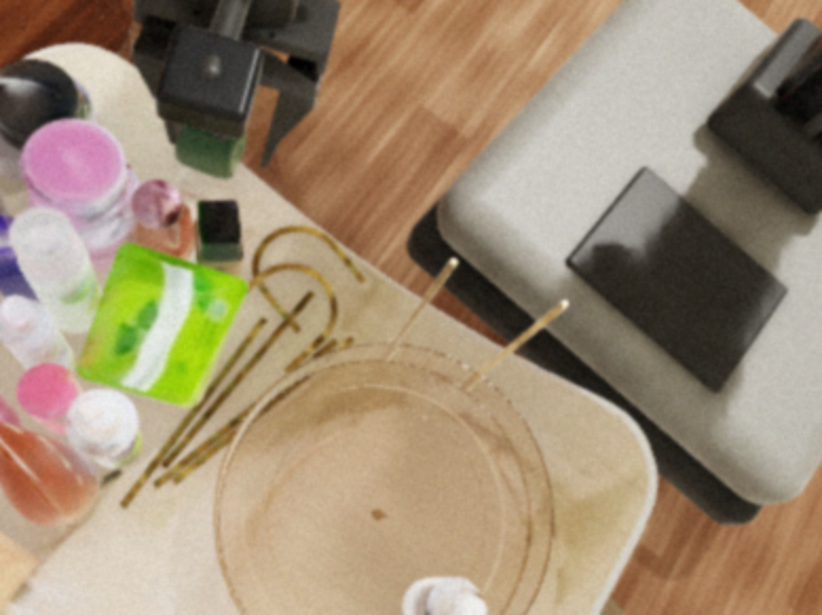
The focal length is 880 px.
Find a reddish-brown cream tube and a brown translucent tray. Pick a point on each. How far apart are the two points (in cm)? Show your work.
Reddish-brown cream tube: pixel (55, 485), depth ~ 48.7 cm
Brown translucent tray: pixel (455, 482), depth ~ 66.9 cm
Gap in the image plane ~ 22.7 cm
Depth gap = 66.9 - 48.7 = 18.2 cm
Straight-line distance = sqrt(gap in the image plane**2 + depth gap**2) = sqrt(22.7**2 + 18.2**2) = 29.1 cm
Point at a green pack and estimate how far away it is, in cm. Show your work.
Location: (155, 307)
Opposite edges: (138, 394), (186, 260)
Span in pixels = sqrt((186 - 138)**2 + (394 - 260)**2) = 142 px
True span ~ 9.6 cm
Depth = focal length * true span / span in pixels = 880 * 9.6 / 142 = 59.5 cm
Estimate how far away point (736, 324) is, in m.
0.88
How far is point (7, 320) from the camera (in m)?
0.52
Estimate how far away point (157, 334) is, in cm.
57.5
